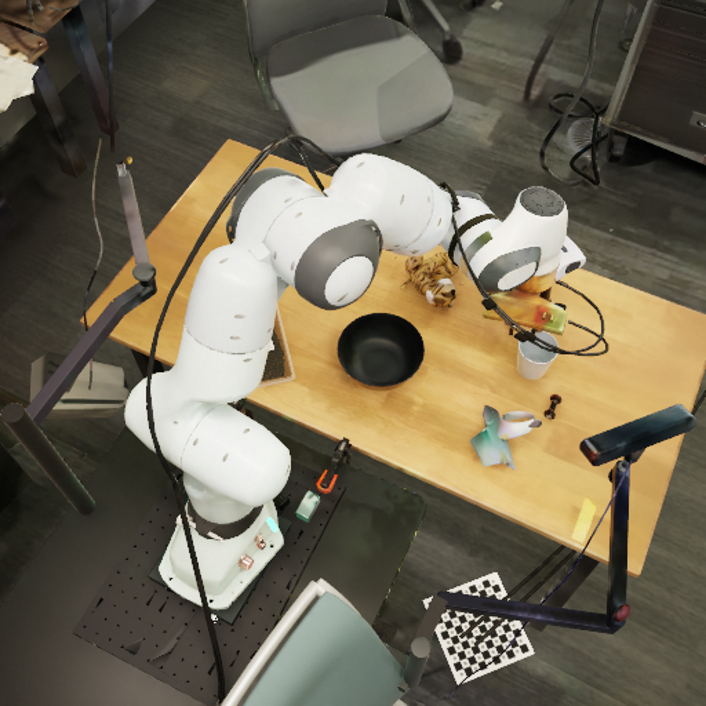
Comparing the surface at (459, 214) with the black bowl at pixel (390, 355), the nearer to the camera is the surface at (459, 214).
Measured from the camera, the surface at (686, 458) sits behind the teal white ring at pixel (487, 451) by 0.8 metres.
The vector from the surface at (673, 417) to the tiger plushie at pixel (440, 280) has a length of 0.6 metres.
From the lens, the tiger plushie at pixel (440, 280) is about 1.7 metres away.
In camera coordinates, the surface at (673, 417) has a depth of 1.2 metres.
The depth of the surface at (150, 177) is 2.9 metres.
